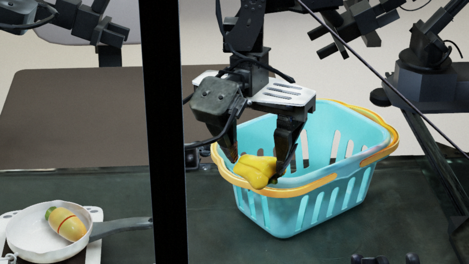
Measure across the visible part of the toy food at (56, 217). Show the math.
Actual size ≈ 3.2 cm
Endpoints: (49, 225), (66, 208)
Size in the image = √((66 − 49)² + (225 − 208)²) = 24 px
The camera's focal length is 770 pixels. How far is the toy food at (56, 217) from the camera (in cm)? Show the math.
Distance = focal length × actual size ÷ size in the image = 770 × 3.2 ÷ 24 = 102.7 cm
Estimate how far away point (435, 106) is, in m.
1.454
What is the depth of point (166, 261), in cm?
46.2
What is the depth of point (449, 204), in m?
1.219
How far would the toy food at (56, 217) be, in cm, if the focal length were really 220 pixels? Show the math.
Distance = focal length × actual size ÷ size in the image = 220 × 3.2 ÷ 24 = 29.3 cm
